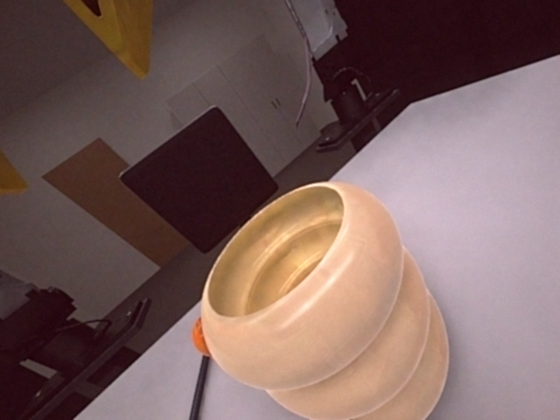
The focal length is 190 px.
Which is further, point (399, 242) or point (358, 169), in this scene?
point (358, 169)

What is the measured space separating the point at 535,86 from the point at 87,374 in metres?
0.71

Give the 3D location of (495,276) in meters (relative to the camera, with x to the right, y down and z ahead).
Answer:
(0.123, 0.038, 0.110)

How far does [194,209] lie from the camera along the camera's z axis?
741 millimetres

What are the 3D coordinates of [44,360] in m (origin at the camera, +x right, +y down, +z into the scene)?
(-0.355, 0.228, 0.290)

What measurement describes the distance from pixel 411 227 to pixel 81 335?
0.51m

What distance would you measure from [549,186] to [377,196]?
0.12 m

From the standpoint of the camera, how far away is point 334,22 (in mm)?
344

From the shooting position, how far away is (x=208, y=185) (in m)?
0.74

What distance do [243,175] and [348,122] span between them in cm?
46.9

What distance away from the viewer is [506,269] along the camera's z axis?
0.357 feet

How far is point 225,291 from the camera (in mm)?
121

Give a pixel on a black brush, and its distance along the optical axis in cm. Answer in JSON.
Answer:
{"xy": [195, 415], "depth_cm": 15.1}

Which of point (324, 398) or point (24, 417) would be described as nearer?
point (324, 398)

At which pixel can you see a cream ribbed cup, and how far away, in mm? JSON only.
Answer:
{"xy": [311, 256], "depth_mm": 160}

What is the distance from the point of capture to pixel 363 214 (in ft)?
0.23

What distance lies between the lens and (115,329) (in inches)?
13.19

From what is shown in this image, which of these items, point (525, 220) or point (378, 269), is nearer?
point (378, 269)

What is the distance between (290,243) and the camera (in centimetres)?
15.6
